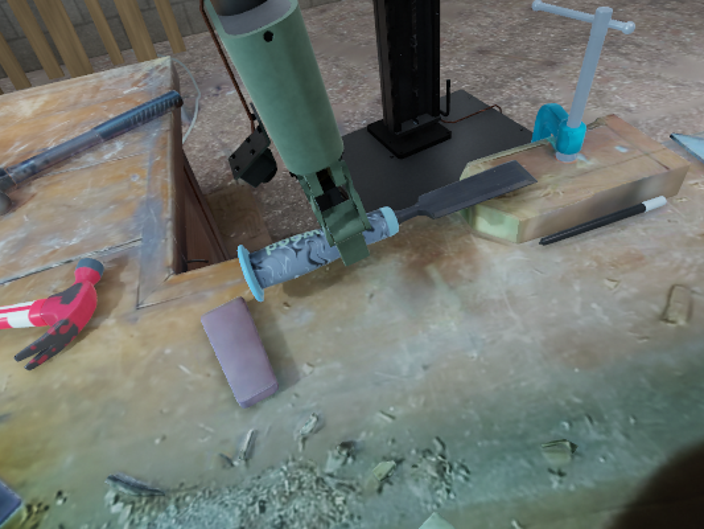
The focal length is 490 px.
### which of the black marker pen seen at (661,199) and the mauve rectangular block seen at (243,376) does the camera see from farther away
The black marker pen.

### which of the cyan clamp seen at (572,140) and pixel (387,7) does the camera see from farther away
Pixel (387,7).

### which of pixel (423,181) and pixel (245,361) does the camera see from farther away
Pixel (423,181).

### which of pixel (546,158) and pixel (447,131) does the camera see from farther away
Pixel (447,131).

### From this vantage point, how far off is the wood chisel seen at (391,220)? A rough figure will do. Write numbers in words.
Forty-one centimetres.

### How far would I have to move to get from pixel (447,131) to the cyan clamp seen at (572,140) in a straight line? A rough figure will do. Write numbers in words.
Ninety-three centimetres.

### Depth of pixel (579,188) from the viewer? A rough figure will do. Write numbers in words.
Forty-four centimetres.

